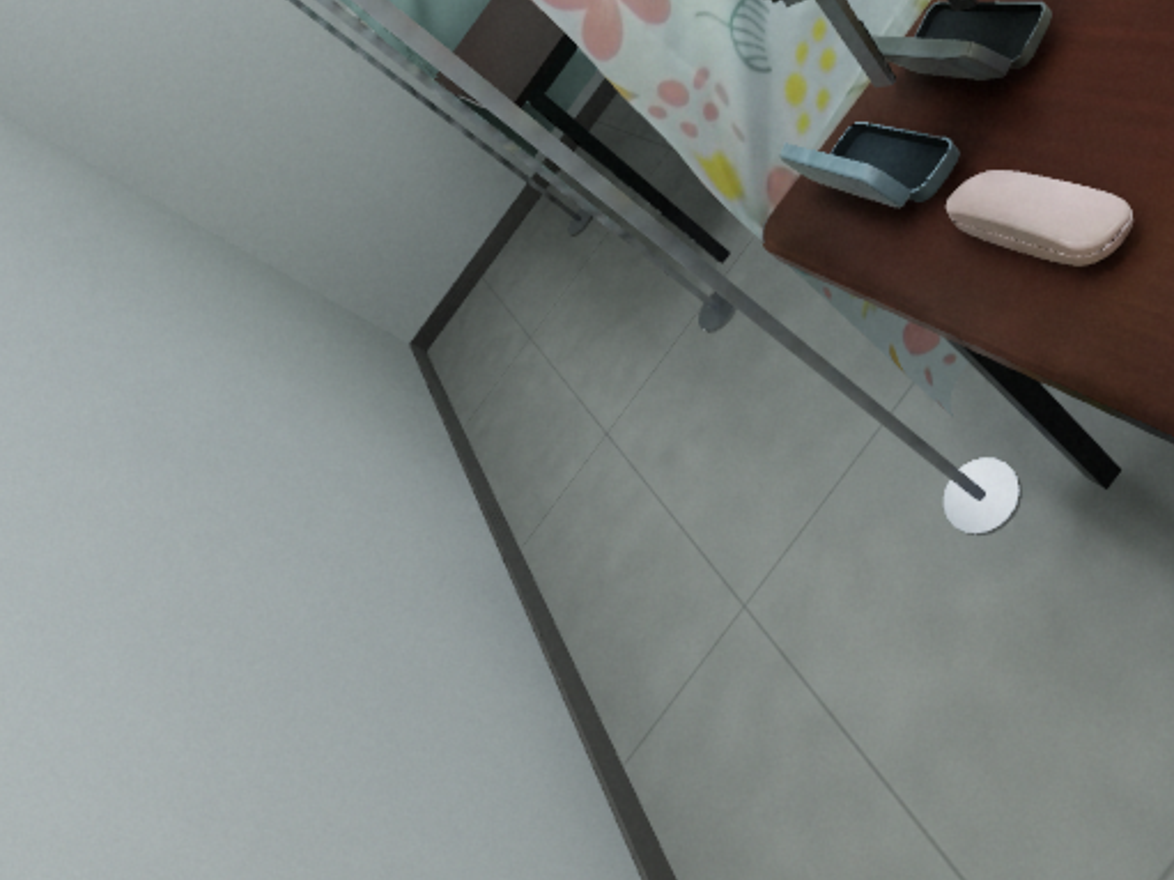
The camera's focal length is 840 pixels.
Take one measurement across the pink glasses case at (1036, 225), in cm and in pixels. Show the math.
True span ≈ 6.4 cm
Edges: (1029, 254), (1048, 177)
Span in the image = √((1048 - 1029)² + (254 - 177)²) = 79 px
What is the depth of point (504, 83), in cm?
208.5
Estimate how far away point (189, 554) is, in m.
1.42
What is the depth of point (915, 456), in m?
1.59
